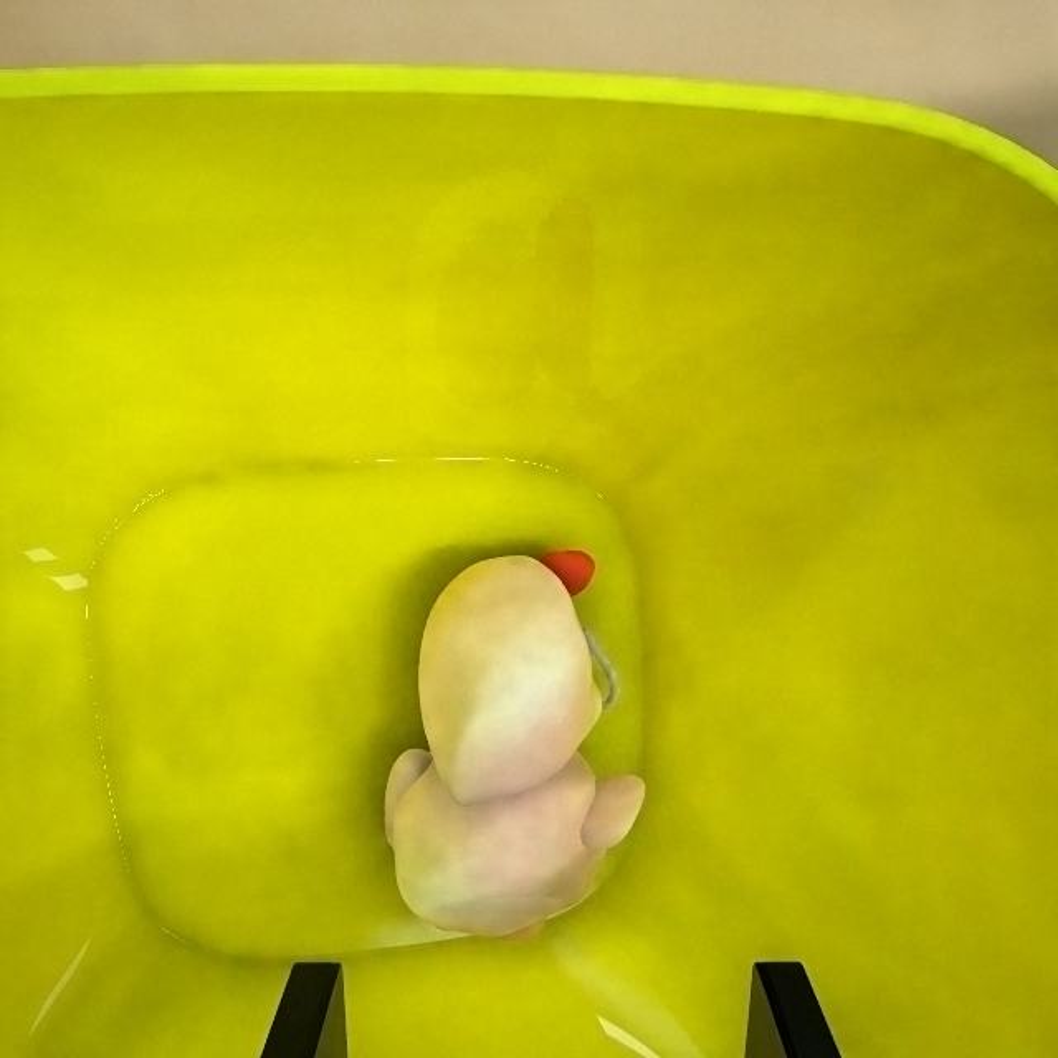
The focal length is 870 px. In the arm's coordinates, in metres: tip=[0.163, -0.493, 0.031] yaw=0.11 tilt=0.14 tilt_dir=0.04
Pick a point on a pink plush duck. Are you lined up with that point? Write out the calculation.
Pink plush duck: at (528, 691)
Where the gripper would land: (526, 903)
Error right in the picture ≈ 0.000 m
Error up in the picture ≈ 0.042 m
Picture right, in the arm's axes = (cos(yaw), sin(yaw)) = (cos(0.11), sin(0.11)) = (0.994, 0.110)
Picture up, in the arm's axes = (-sin(yaw), cos(yaw)) = (-0.110, 0.994)
Move = error right * picture right + error up * picture up = 0.000 * (0.994, 0.110) + 0.042 * (-0.110, 0.994) = (-0.005, 0.042) m
Target = tip + move = (0.163, -0.493) + (-0.005, 0.042) = (0.158, -0.451) m
Length of the move = sqrt((-0.005)^2 + 0.042^2) = 0.042 m
Lined up (within 0.02 m)? 0.042 >= 0.02, so no
